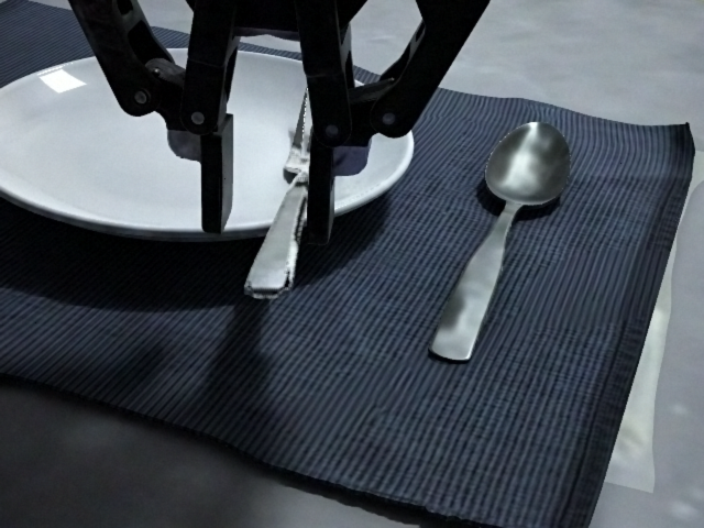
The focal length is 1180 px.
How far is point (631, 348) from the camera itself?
0.437m

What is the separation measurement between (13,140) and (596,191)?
0.874 feet

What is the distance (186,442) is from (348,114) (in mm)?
117

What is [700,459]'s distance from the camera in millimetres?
387

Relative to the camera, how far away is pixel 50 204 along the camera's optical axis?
0.470 metres

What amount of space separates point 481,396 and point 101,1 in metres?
0.181

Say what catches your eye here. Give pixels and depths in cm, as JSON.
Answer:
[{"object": "spoon", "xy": [545, 173], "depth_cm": 54.8}, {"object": "fork", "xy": [274, 264], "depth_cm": 40.7}]

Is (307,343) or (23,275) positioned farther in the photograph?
(23,275)

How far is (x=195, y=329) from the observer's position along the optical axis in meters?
0.430

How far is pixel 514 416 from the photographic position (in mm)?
397

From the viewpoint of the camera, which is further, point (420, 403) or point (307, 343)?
point (307, 343)

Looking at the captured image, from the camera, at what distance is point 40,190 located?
48.6cm

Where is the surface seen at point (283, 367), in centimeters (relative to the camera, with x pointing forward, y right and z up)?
(41.3, -2.4, -3.6)

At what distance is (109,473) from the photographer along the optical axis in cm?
36.4

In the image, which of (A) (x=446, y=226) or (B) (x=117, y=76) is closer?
(B) (x=117, y=76)

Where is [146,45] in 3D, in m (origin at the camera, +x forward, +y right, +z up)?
(0.393, -0.069, 0.073)

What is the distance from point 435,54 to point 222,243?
15.7 cm

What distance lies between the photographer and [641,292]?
47.2cm
